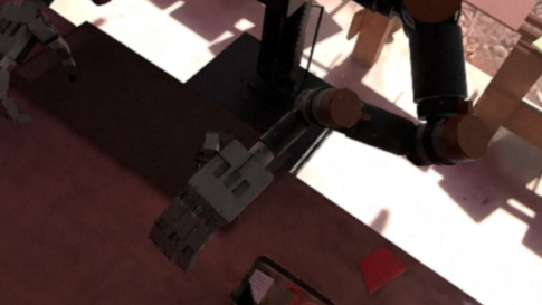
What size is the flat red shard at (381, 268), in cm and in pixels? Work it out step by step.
Actual size ~ 7.3 cm
Edges: (371, 253), (389, 281)
Size in pixels = sqrt((389 - 371)**2 + (281 - 253)**2) = 33 px
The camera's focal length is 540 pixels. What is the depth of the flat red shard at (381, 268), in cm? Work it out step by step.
Distance from the camera = focal length * actual size / size in pixels = 540 * 7.3 / 33 = 119.5 cm
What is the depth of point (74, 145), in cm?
126.0
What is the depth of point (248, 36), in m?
2.151
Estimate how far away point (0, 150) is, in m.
1.218
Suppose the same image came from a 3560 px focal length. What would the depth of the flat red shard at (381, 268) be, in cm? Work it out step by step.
Distance from the camera = focal length * actual size / size in pixels = 3560 * 7.3 / 33 = 787.5 cm
